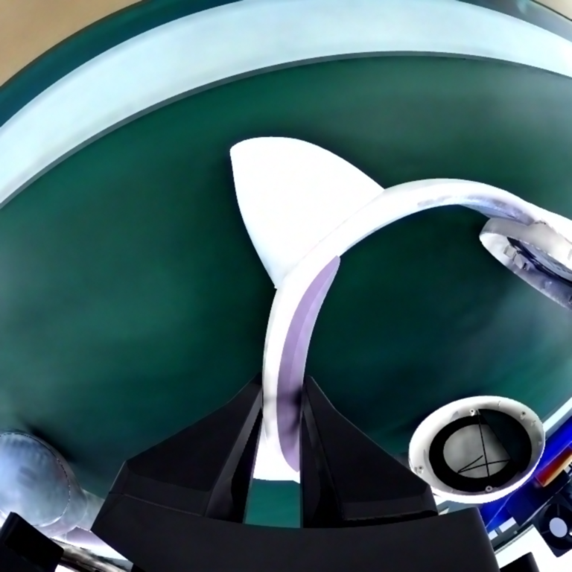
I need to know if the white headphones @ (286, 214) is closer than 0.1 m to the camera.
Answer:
yes
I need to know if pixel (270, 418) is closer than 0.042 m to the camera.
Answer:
no
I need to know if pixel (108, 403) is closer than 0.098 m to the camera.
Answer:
no
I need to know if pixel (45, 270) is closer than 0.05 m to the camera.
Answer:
no
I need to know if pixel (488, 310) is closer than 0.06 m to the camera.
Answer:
no
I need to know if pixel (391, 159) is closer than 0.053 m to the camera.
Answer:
no
